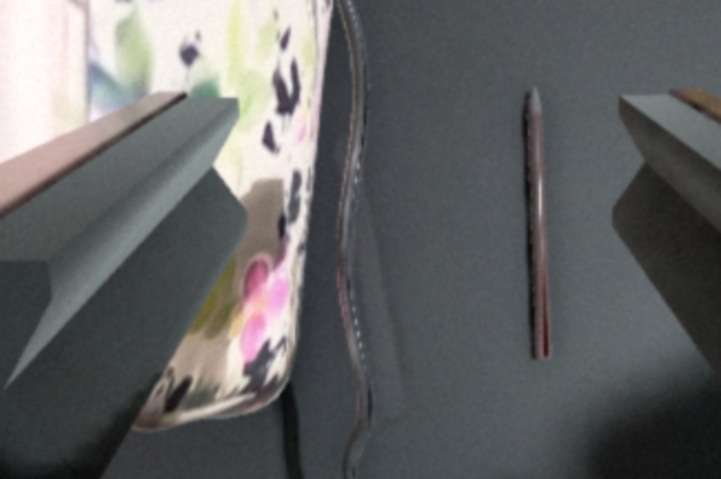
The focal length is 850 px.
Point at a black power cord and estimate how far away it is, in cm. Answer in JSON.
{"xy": [360, 134], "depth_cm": 24.4}
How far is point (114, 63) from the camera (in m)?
0.163
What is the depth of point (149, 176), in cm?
8.2
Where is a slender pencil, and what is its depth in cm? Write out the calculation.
Position in the image: (537, 162)
Edges: (533, 87), (543, 359)
Span in pixels = √((543 − 533)² + (359 − 87)²) = 272 px
Actual span ≈ 9.3 cm
Depth = focal length × actual span / span in pixels = 850 × 9.3 / 272 = 29.1 cm
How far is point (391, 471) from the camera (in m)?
0.283
